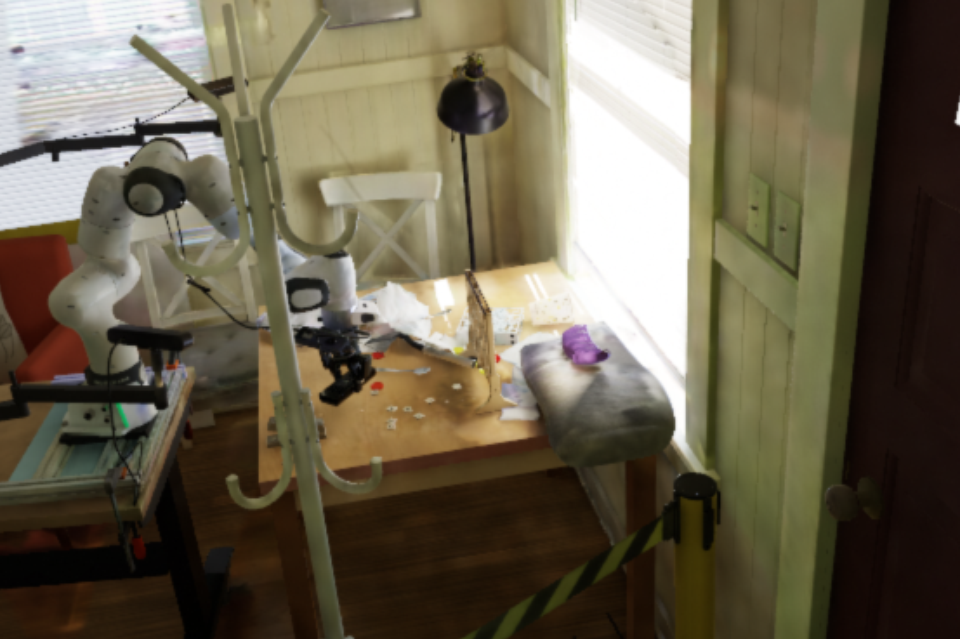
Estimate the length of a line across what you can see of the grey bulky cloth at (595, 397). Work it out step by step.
Actual span: about 27.8 cm
Opposite edges: (543, 415), (657, 377)
Span in the image = sqrt((657 - 543)^2 + (415 - 377)^2) = 120 px
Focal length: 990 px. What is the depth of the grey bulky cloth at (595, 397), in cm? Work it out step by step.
Depth = focal length * actual span / span in the image = 990 * 27.8 / 120 = 229.3 cm
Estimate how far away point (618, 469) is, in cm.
281.1
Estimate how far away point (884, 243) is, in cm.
132.4
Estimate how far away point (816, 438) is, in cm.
153.3
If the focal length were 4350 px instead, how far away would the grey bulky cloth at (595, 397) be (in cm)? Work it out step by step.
Depth = focal length * actual span / span in the image = 4350 * 27.8 / 120 = 1007.8 cm
